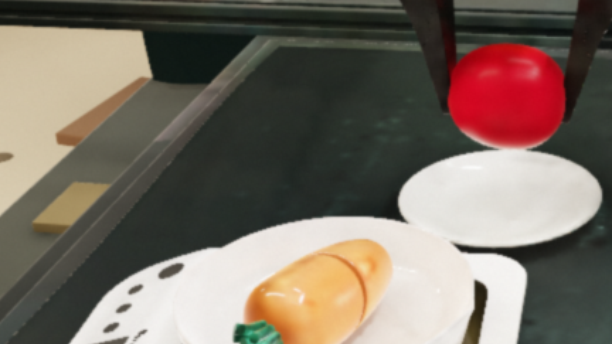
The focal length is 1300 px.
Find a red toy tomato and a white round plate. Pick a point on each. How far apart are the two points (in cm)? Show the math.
Red toy tomato: pixel (485, 91), depth ≈ 56.7 cm
White round plate: pixel (564, 198), depth ≈ 64.3 cm
Offset in the image plane ≈ 6.1 cm
Depth offset = 64.3 - 56.7 = 7.6 cm
Total distance = √(offset in the image plane² + depth offset²) = √(6.1² + 7.6²) = 9.7 cm
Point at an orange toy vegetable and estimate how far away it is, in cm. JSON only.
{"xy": [310, 324], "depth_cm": 44.9}
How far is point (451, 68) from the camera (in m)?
0.588
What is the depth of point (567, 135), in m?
0.717
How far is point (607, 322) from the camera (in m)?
0.551
